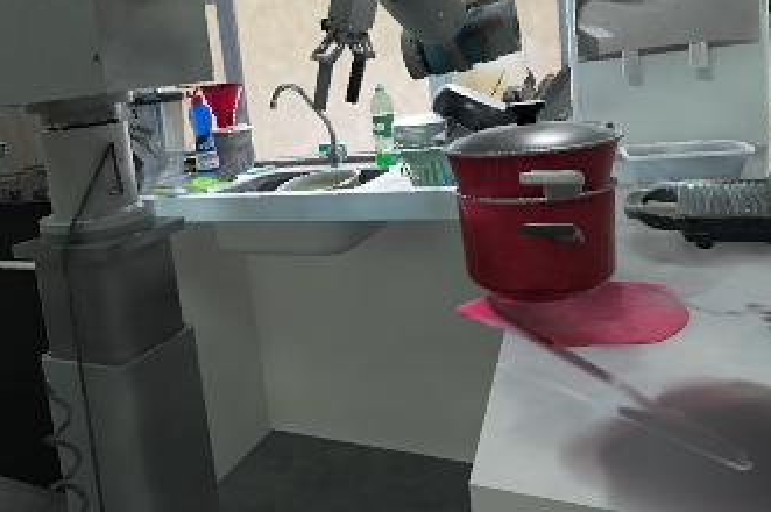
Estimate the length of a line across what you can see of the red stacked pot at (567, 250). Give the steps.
Physical span ≈ 15.3 cm
Edges: (461, 230), (614, 203)
Apparent span = √((614 - 461)² + (230 - 203)²) = 155 px
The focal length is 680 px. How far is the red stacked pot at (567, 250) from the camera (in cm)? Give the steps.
Distance from the camera = focal length × physical span / apparent span = 680 × 15.3 / 155 = 67.1 cm
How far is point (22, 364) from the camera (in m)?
1.96
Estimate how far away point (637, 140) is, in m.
1.19
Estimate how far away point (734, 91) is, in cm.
110.9
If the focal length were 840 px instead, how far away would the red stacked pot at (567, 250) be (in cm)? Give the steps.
Distance from the camera = focal length × physical span / apparent span = 840 × 15.3 / 155 = 82.9 cm
